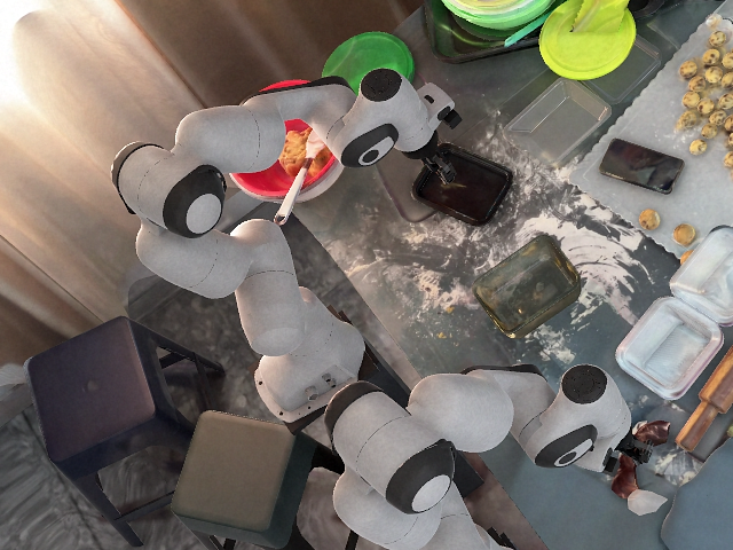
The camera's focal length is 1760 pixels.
The black phone located at (624, 156) width, in metres? Format: JSON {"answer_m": 0.08}
how big is the black phone located at (624, 156) lengthwise
Answer in metres. Format: JSON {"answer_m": 0.15}
depth from camera for the clear box located at (549, 146)
Answer in metres. Format: JSON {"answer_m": 3.39}
Need the closer of the dark stool located at (108, 402) and the light grey scalloped sheet located at (649, 126) to the camera. Format: JSON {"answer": "light grey scalloped sheet"}
